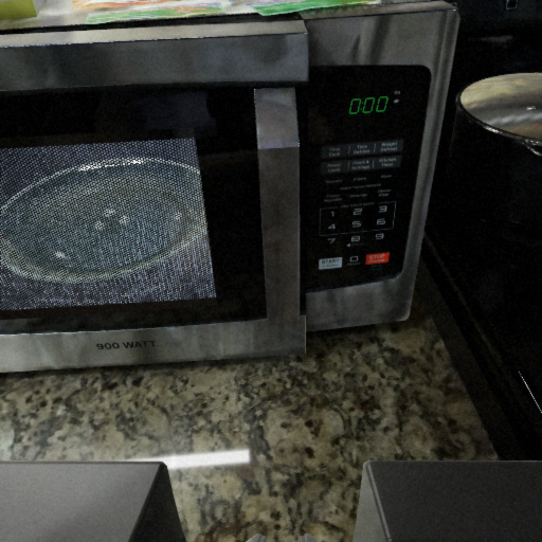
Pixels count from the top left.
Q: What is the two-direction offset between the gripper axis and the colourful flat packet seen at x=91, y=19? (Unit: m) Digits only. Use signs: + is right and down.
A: -0.125, -0.156
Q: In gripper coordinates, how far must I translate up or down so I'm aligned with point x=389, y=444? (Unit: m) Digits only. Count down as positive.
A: +0.149
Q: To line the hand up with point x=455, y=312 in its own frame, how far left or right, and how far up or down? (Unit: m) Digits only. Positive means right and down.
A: +0.156, +0.080
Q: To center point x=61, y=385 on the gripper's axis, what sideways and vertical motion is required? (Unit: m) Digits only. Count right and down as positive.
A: -0.202, +0.141
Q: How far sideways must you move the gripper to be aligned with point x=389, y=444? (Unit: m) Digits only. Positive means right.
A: +0.084
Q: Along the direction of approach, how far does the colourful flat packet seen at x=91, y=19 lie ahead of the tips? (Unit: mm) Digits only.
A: 249
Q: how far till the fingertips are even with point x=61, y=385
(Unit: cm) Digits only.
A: 27.8
